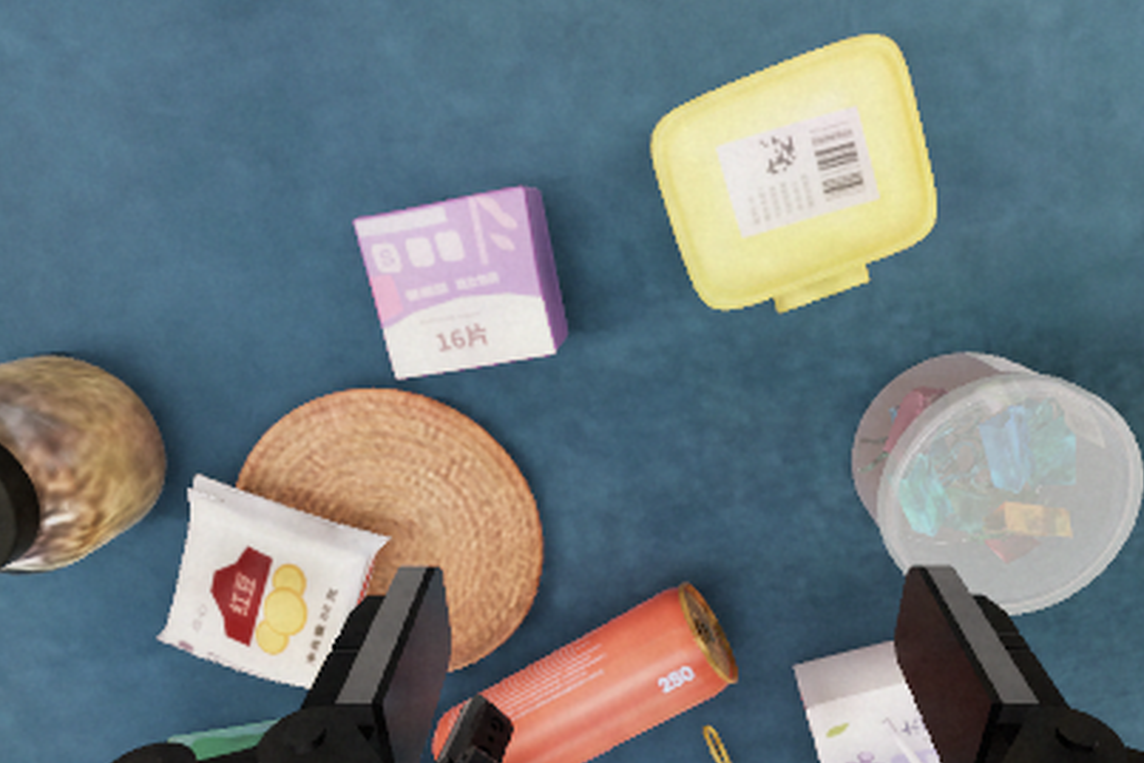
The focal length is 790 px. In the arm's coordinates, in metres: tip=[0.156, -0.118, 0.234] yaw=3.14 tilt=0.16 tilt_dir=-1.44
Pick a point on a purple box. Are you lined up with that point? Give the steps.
Purple box: pixel (469, 307)
Going straight down, the gripper lands at: (661, 364)
Error right in the picture ≈ -0.078 m
Error up in the picture ≈ 0.032 m
Picture right, in the arm's axes = (cos(yaw), sin(yaw)) = (cos(3.14), sin(3.14)) = (-1.000, 0.002)
Picture up, in the arm's axes = (-sin(yaw), cos(yaw)) = (-0.002, -1.000)
Move = error right × picture right + error up × picture up = -0.078 × (-1.000, 0.002) + 0.032 × (-0.002, -1.000) = (0.078, -0.032) m
Target = tip + move = (0.156, -0.118) + (0.078, -0.032) = (0.234, -0.150) m
Length of the move = √(0.078² + (-0.032)²) = 0.084 m
Lined up (within 0.02 m)? 0.084 ≥ 0.02, so no
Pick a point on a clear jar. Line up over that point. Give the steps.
Clear jar: pixel (63, 418)
Going straight down, the gripper lands at: (661, 364)
Error right in the picture ≈ -0.250 m
Error up in the picture ≈ -0.012 m
Picture right, in the arm's axes = (cos(yaw), sin(yaw)) = (cos(3.14), sin(3.14)) = (-1.000, 0.002)
Picture up, in the arm's axes = (-sin(yaw), cos(yaw)) = (-0.002, -1.000)
Move = error right × picture right + error up × picture up = -0.250 × (-1.000, 0.002) + (-0.012) × (-0.002, -1.000) = (0.250, 0.011) m
Target = tip + move = (0.156, -0.118) + (0.250, 0.011) = (0.406, -0.107) m
Length of the move = √(0.250² + 0.011²) = 0.250 m
Lined up before moving (within 0.02 m)? 0.250 ≥ 0.02, so no
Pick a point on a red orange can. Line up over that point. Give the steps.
Red orange can: pixel (586, 690)
Going straight down, the gripper lands at: (661, 364)
Error right in the picture ≈ -0.035 m
Error up in the picture ≈ -0.144 m
Picture right, in the arm's axes = (cos(yaw), sin(yaw)) = (cos(3.14), sin(3.14)) = (-1.000, 0.002)
Picture up, in the arm's axes = (-sin(yaw), cos(yaw)) = (-0.002, -1.000)
Move = error right × picture right + error up × picture up = -0.035 × (-1.000, 0.002) + (-0.144) × (-0.002, -1.000) = (0.035, 0.144) m
Target = tip + move = (0.156, -0.118) + (0.035, 0.144) = (0.191, 0.026) m
Length of the move = √(0.035² + 0.144²) = 0.148 m
Lined up before moving (within 0.02 m)? 0.148 ≥ 0.02, so no
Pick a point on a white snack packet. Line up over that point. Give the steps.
White snack packet: pixel (251, 619)
Going straight down, the gripper lands at: (661, 364)
Error right in the picture ≈ -0.194 m
Error up in the picture ≈ -0.114 m
Picture right, in the arm's axes = (cos(yaw), sin(yaw)) = (cos(3.14), sin(3.14)) = (-1.000, 0.002)
Picture up, in the arm's axes = (-sin(yaw), cos(yaw)) = (-0.002, -1.000)
Move = error right × picture right + error up × picture up = -0.194 × (-1.000, 0.002) + (-0.114) × (-0.002, -1.000) = (0.194, 0.114) m
Target = tip + move = (0.156, -0.118) + (0.194, 0.114) = (0.350, -0.004) m
Length of the move = √(0.194² + 0.114²) = 0.225 m
Lined up before moving (within 0.02 m)? 0.225 ≥ 0.02, so no
